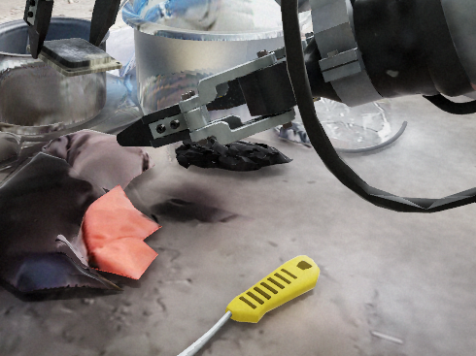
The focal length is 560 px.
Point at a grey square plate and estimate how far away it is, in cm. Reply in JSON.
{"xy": [73, 51], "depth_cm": 50.3}
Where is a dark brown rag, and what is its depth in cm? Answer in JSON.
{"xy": [41, 214], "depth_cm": 50.3}
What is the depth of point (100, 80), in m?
0.748
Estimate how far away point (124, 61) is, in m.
0.913
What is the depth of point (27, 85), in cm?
68.7
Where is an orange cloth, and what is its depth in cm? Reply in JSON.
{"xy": [126, 227], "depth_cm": 52.2}
